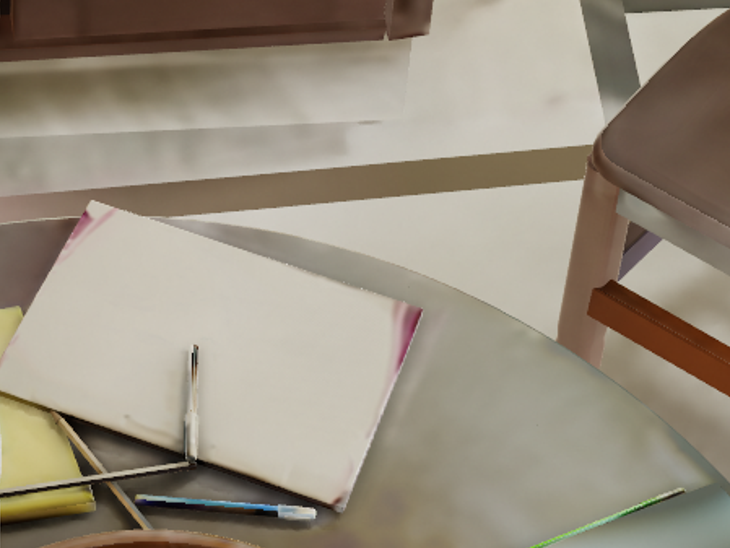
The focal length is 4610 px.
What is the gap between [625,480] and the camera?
3.749 metres

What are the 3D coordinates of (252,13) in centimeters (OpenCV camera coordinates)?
(-11.7, -27.0, 479.7)

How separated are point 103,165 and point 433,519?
4.263 ft

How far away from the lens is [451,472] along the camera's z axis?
374.1cm

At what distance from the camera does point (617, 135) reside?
4367 mm

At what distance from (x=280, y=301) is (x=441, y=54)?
1.285m

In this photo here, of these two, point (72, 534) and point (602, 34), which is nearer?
point (72, 534)

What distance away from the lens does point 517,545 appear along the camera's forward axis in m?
3.697

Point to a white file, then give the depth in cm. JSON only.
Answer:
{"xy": [291, 369], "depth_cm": 378.1}

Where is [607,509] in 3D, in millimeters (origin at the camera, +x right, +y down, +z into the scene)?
(196, 190, 3728)

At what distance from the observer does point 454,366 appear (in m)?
3.815

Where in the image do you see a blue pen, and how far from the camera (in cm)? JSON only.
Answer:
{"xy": [223, 506], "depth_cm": 368.8}

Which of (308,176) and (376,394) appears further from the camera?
(308,176)

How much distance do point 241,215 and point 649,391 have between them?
477 mm

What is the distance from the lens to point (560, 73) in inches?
199.69

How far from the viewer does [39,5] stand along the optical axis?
15.550ft

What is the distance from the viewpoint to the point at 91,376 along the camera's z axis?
3.760 m

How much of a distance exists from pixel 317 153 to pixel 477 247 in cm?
21.0

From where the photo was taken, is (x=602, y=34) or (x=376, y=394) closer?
(x=376, y=394)
